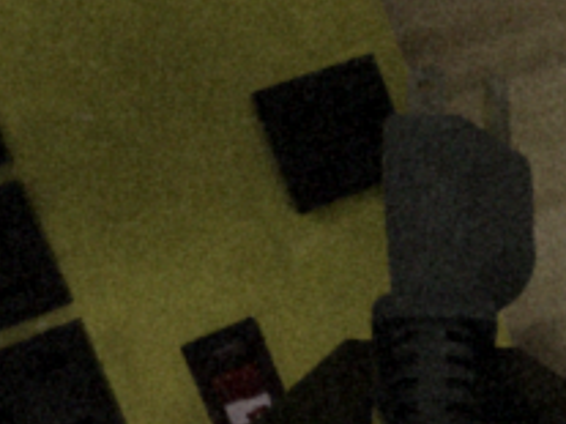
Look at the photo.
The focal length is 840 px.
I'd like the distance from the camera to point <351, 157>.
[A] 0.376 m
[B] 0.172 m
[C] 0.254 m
[B]
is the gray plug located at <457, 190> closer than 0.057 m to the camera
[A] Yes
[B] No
[B]
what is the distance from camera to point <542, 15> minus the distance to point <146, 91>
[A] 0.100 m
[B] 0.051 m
[B]
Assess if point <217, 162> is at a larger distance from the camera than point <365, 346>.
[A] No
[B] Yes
[B]
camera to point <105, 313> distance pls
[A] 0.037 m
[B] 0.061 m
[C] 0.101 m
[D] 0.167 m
[D]
